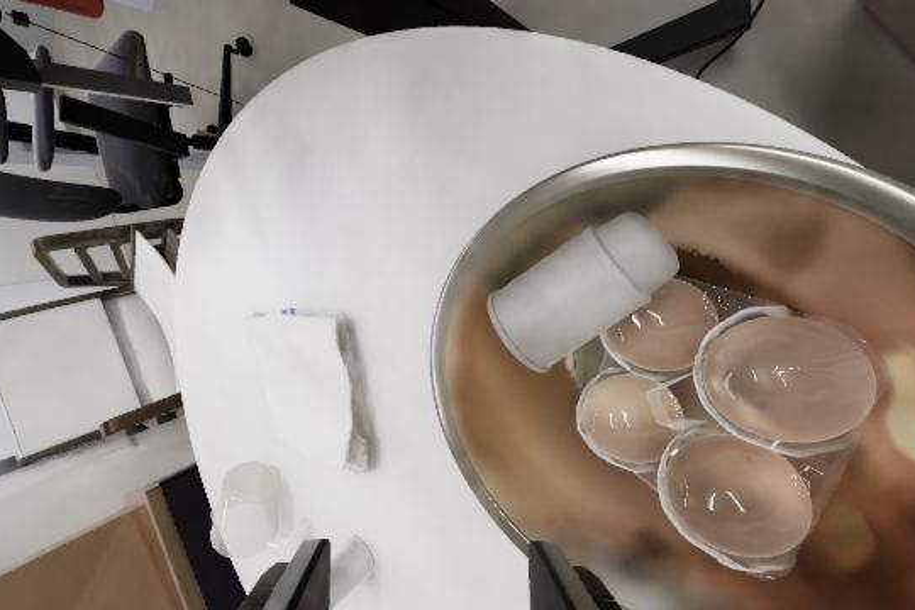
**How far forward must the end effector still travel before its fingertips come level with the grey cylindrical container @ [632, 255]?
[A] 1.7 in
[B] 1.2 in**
[B] 1.2 in

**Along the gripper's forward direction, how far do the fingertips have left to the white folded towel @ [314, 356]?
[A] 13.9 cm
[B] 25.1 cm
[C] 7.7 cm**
[B] 25.1 cm

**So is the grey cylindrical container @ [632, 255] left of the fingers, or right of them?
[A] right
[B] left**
[A] right

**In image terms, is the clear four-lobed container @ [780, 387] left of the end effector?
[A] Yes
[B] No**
[B] No

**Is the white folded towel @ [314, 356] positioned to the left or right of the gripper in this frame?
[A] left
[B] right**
[A] left

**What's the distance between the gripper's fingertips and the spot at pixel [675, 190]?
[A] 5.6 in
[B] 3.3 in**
[A] 5.6 in

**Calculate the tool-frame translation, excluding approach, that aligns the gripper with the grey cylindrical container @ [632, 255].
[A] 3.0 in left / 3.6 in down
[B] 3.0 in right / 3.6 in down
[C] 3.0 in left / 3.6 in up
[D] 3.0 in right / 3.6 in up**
[D] 3.0 in right / 3.6 in up

